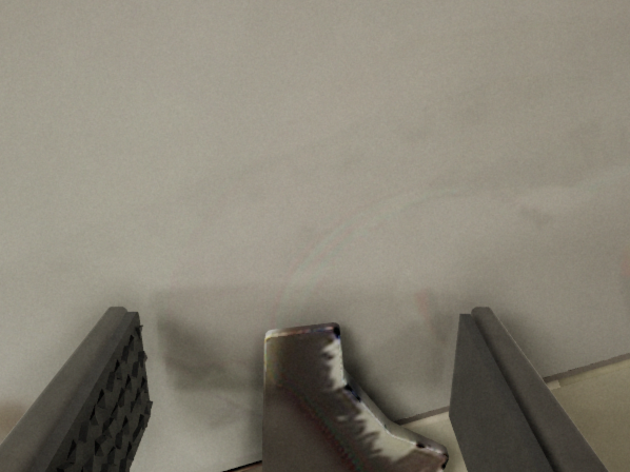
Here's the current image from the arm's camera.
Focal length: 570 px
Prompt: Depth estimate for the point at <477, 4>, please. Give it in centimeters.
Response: Approximately 9.5 centimeters.

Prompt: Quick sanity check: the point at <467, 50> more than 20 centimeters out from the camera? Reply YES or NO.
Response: NO.

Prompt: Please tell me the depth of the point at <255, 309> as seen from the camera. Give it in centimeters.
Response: That's 11.9 centimeters.

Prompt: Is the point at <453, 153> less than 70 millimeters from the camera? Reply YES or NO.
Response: NO.

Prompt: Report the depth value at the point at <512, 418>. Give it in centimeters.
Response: 8.2 centimeters or so.

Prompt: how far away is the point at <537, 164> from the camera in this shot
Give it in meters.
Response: It's 0.106 meters away.

